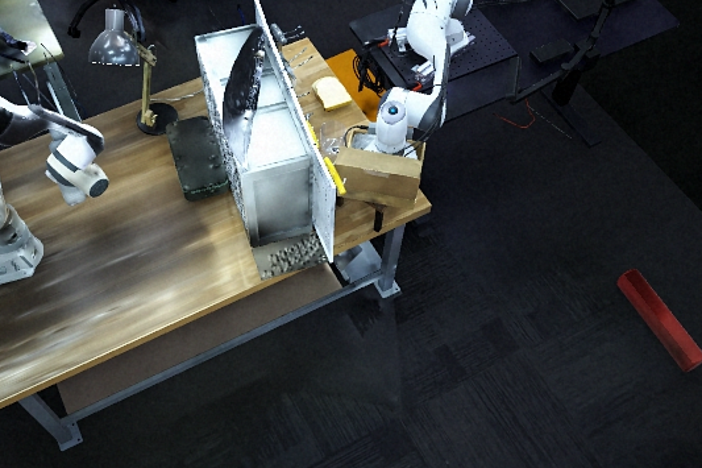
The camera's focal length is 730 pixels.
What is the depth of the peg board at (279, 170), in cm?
233.2
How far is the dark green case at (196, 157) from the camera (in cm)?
247.6
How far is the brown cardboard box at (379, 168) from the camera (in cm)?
203.5
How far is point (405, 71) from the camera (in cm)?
272.9
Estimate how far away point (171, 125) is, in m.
2.543
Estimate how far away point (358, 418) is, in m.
2.857
